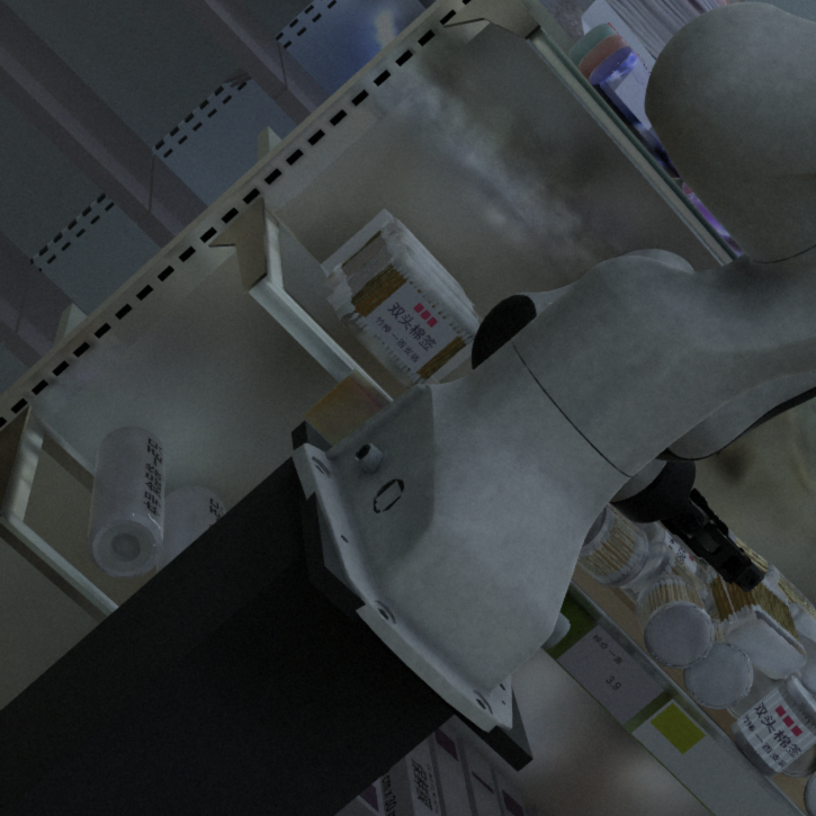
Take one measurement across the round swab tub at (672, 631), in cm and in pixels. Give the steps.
Physical span ≈ 5.6 cm
Opposite edges: (642, 631), (705, 611)
Span in pixels = sqrt((705 - 642)^2 + (631 - 611)^2) = 66 px
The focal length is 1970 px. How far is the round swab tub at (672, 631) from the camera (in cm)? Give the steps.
Depth = focal length * physical span / span in pixels = 1970 * 5.6 / 66 = 167.2 cm
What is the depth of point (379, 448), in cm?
115.4
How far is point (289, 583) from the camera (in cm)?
111.4
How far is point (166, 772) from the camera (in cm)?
114.6
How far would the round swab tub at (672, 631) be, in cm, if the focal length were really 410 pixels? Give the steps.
Depth = focal length * physical span / span in pixels = 410 * 5.6 / 66 = 34.8 cm
